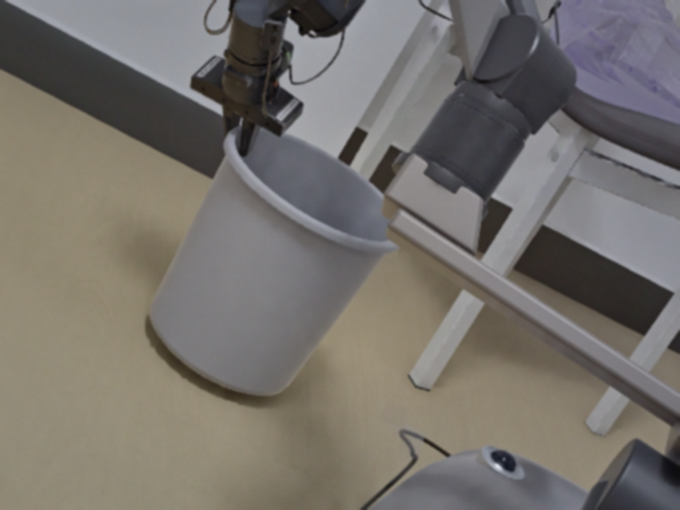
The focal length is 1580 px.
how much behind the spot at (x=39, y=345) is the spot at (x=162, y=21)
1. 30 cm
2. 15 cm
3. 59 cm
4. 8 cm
3
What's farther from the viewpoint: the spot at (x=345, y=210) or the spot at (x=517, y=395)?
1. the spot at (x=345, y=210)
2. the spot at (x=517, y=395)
2
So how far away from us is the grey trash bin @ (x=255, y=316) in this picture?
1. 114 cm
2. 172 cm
2
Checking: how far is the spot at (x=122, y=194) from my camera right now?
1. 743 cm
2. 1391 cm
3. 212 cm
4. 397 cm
3
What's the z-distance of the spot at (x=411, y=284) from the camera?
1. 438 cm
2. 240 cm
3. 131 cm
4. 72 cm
2
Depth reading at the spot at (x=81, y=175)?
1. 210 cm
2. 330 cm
1
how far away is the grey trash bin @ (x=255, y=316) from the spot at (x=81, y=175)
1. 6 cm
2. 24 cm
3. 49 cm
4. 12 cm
3
